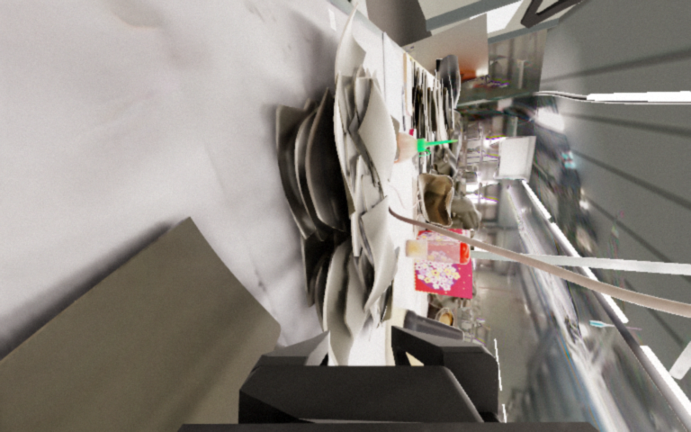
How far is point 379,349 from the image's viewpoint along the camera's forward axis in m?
0.495

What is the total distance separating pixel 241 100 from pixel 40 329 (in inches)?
6.36

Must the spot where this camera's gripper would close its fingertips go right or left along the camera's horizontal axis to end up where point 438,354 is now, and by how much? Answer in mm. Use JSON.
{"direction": "right", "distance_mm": 24}

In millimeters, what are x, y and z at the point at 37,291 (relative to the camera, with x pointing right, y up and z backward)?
(-122, -30, -89)

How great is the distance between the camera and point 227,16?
0.529 ft

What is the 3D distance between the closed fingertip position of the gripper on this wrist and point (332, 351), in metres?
0.091

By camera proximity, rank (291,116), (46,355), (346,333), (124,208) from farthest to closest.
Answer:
1. (346,333)
2. (291,116)
3. (124,208)
4. (46,355)

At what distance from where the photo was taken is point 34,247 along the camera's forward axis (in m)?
0.089

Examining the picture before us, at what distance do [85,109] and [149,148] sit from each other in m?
0.026

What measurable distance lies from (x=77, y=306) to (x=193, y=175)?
82 mm

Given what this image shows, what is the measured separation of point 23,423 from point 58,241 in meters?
0.063

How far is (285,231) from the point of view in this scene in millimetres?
219

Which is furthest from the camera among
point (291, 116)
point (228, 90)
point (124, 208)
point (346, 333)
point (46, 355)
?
point (346, 333)

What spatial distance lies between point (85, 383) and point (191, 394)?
50 millimetres

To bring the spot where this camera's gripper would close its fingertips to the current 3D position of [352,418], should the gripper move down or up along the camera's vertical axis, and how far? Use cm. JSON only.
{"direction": "up", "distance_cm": 2.7}

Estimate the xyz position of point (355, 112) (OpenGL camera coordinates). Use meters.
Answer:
(0.012, 0.115, -0.251)

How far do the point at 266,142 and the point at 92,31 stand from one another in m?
0.107

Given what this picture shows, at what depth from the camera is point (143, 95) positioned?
119 mm

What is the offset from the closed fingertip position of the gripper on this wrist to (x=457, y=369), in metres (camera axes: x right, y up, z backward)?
(0.030, 0.028, 0.073)

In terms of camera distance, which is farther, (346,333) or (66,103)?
(346,333)

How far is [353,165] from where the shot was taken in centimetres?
24.7

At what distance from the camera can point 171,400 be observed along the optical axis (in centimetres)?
11.5

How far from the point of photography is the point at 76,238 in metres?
0.098

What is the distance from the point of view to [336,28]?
305mm

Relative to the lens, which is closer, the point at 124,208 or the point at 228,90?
the point at 124,208

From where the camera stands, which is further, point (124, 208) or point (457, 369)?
point (124, 208)

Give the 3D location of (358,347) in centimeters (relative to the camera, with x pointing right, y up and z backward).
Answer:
(2.3, -22.8, -38.8)
